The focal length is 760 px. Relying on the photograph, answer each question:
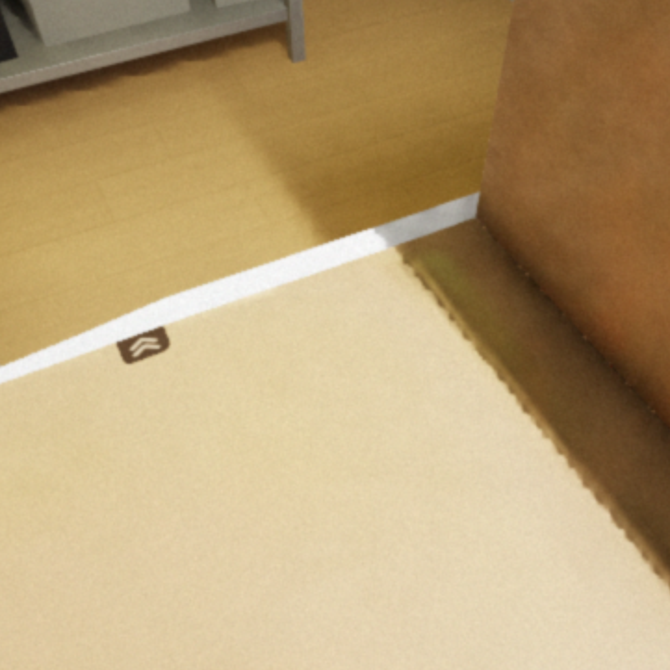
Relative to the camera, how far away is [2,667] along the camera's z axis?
169 millimetres

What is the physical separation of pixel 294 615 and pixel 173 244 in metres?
1.218

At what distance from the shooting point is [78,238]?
1.356 metres

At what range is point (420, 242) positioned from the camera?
25.8 cm

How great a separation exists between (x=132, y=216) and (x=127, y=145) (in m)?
0.203

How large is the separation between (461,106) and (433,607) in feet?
4.993

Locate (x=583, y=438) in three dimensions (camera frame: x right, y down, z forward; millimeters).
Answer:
(69, 29, 207)

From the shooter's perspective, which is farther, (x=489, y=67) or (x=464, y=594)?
(x=489, y=67)

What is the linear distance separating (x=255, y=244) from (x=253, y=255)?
27 millimetres

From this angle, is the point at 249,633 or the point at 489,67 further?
the point at 489,67

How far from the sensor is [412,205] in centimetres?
140.1

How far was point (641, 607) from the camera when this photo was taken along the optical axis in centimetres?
17.6

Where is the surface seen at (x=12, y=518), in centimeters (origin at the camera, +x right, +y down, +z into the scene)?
(-8.3, 4.7, 19.3)

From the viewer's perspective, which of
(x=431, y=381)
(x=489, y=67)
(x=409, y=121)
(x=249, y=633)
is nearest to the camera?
(x=249, y=633)

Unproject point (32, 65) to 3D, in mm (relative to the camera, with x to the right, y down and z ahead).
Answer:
(-561, -493, 1496)

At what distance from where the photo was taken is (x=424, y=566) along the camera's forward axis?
184 millimetres

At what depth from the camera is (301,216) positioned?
1.386 metres

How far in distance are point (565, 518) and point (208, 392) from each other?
104mm

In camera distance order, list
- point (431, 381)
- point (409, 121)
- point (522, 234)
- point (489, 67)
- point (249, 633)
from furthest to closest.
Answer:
point (489, 67)
point (409, 121)
point (522, 234)
point (431, 381)
point (249, 633)

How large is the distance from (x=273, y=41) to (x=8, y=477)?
1.688 m

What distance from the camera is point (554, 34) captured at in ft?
0.656

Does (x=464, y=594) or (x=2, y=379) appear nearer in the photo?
(x=464, y=594)

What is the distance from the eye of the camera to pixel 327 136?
1.532 meters
